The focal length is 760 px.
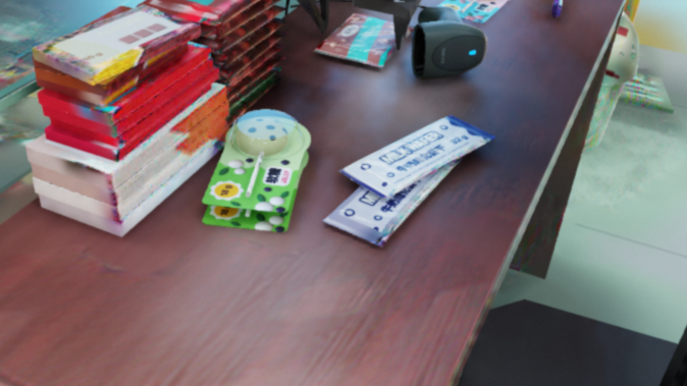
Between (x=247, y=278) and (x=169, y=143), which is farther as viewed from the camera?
(x=169, y=143)

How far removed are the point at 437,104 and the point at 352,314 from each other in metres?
0.35

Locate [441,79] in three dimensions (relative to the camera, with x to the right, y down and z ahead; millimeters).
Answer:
(117, -134, 905)

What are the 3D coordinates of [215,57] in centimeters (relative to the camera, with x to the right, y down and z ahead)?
(-12.3, -13.1, 73.4)

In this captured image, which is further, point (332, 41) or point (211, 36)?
point (332, 41)

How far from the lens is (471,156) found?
2.538 feet

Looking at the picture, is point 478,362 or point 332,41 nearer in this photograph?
point 332,41

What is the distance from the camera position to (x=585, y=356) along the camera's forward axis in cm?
124.5

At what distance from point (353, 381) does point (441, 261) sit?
0.15 m

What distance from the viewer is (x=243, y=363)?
1.764 feet

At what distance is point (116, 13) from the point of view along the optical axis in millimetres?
672

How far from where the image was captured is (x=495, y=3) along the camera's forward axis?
1105mm

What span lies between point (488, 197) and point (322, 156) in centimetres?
16.7

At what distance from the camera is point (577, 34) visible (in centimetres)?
103.8

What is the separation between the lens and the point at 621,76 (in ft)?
6.71

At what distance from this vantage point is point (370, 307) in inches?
23.25

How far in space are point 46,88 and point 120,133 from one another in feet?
0.24

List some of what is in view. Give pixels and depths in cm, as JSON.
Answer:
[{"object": "red chocolate box", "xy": [108, 112], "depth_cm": 59.5}]
